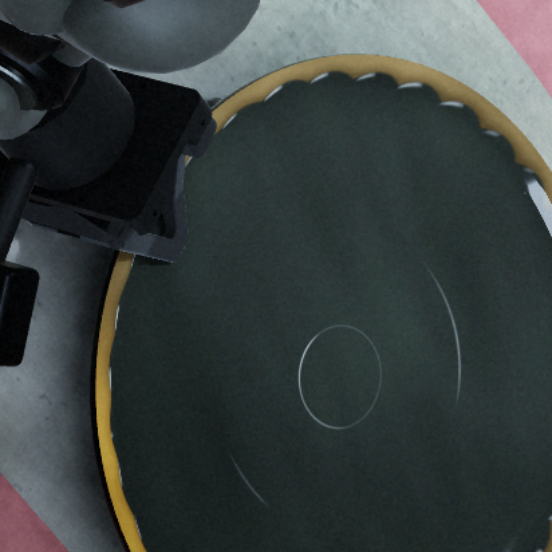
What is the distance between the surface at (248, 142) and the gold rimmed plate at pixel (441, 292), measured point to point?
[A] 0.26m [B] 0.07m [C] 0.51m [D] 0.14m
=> [D] 0.14m
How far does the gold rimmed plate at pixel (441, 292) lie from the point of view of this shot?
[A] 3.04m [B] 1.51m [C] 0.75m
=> [B] 1.51m
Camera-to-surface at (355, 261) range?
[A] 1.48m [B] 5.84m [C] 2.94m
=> [A] 1.48m
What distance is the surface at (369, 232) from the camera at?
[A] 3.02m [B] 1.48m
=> [B] 1.48m
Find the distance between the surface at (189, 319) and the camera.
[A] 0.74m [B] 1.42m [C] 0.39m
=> [B] 1.42m
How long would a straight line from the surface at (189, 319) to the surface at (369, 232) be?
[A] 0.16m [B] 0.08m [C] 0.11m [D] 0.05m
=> [C] 0.11m
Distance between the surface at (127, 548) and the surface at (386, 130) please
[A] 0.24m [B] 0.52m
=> [A] 0.24m
